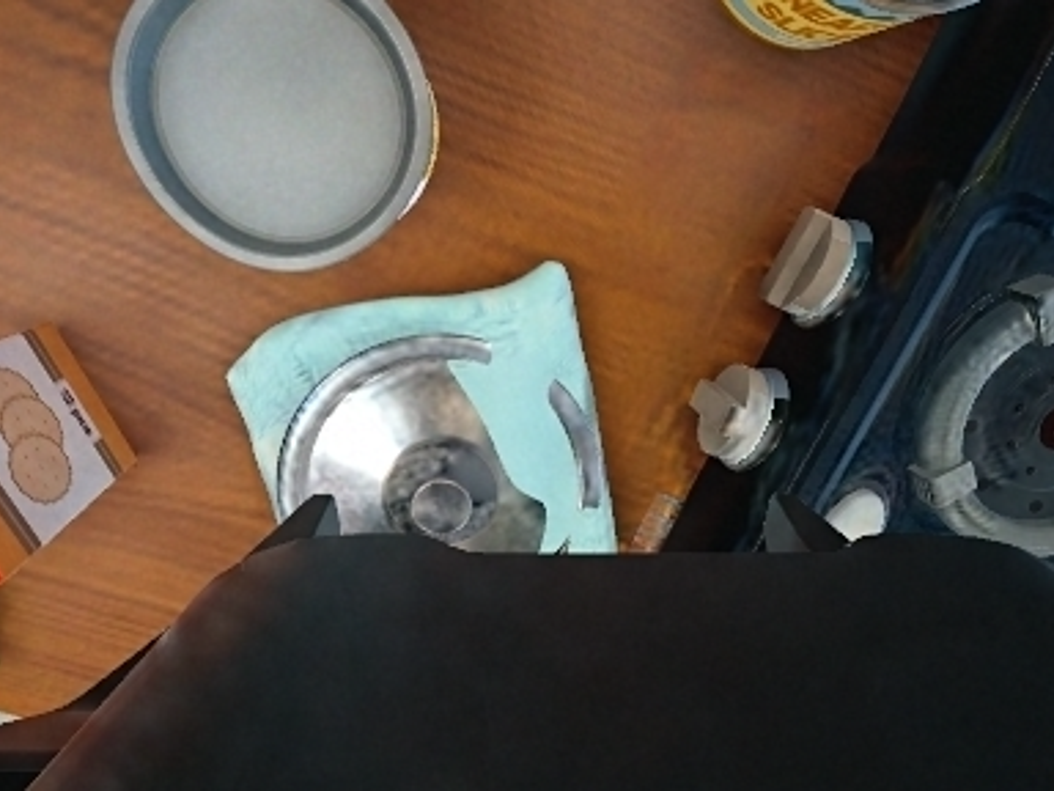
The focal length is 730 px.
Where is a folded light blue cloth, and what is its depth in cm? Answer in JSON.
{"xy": [520, 361], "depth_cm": 21.3}
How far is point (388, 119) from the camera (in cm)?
16.1
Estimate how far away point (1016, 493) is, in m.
0.212
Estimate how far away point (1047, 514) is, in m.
0.215
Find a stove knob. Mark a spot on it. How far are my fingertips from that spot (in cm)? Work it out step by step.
Where the fingertips would meet: at (552, 513), depth ≈ 14.5 cm
Stove knob: at (725, 418), depth ≈ 20.9 cm
Forward = object depth − fingertip depth = 20.9 − 14.5 = 6.4 cm
Right of the fingertips ≈ 5.3 cm
Down from the fingertips ≈ -1.7 cm
Distance = √(forward² + right² + down²) = √(6.4² + 5.3² + (-1.7)²) = 8.5 cm
